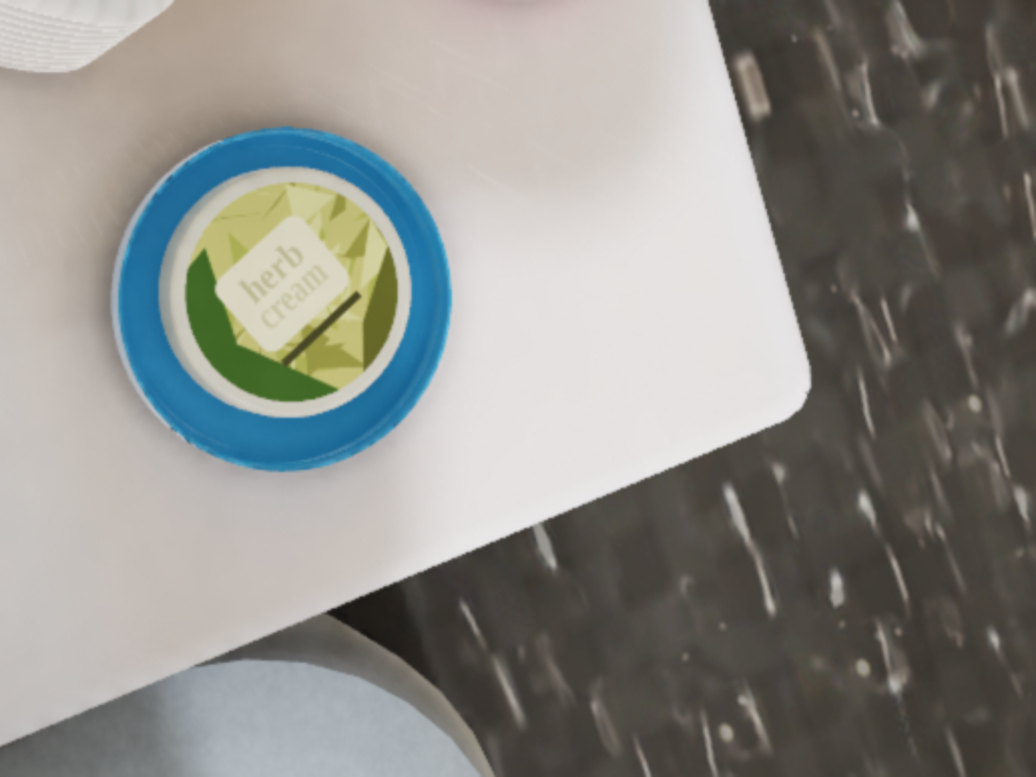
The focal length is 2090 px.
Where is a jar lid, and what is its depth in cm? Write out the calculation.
Location: (288, 326)
Edge pixels: (159, 292), (411, 292)
Size in pixels = 411 - 159 = 252 px
Actual size ≈ 9.8 cm
Distance = focal length × actual size / size in pixels = 2090 × 9.8 / 252 = 81.3 cm
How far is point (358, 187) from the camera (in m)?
0.83
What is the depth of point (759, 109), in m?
1.40
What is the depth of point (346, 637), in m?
1.07
